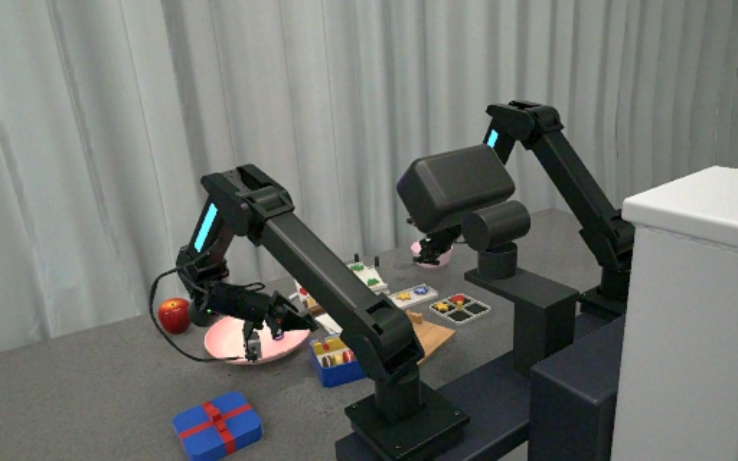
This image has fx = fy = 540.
hey which is further back, the point at (365, 450) or the point at (670, 324) The point at (365, 450).
closest to cam between the red apple at (178, 309) and the blue rectangular box at (208, 434)? The blue rectangular box.
Which one is farther, camera-wise: the tray at (454, 316) or the point at (578, 460)? The tray at (454, 316).
